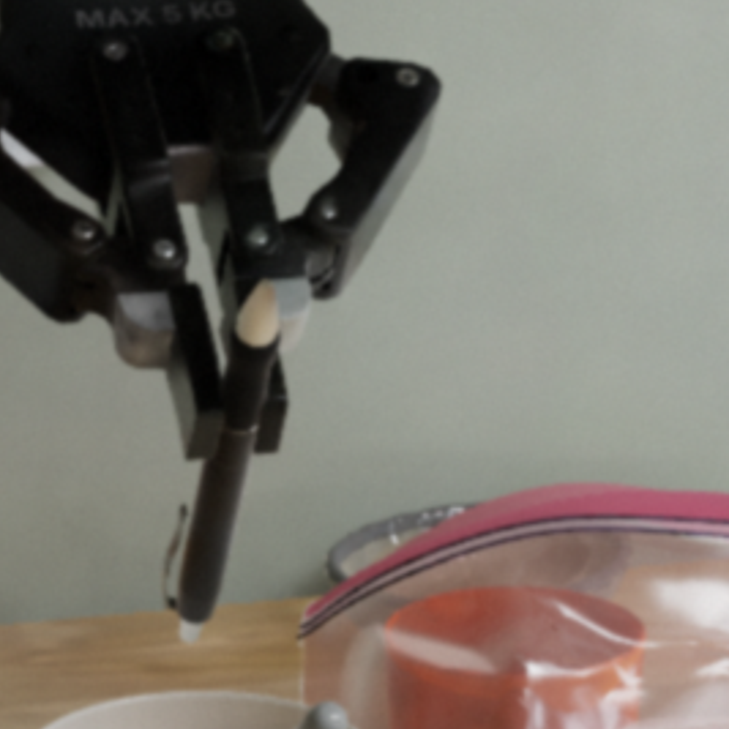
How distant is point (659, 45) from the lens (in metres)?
1.504

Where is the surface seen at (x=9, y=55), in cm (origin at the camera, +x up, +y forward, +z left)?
(7.3, 114.3, 8.4)

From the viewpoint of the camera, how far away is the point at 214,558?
3.750ft

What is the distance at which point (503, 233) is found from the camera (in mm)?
1508

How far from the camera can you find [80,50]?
1147mm

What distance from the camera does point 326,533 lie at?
1521 mm

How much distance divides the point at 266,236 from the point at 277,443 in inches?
1.94

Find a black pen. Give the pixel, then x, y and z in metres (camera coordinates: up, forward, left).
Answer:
(219, 506), at (-0.033, 1.125, 0.034)

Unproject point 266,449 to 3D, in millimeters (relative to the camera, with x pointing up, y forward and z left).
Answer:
(-19, 1109, 23)

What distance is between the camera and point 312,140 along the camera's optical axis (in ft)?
4.863

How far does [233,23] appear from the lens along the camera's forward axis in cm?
115.8

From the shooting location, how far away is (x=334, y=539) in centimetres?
152.2

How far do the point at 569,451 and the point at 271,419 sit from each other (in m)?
0.444
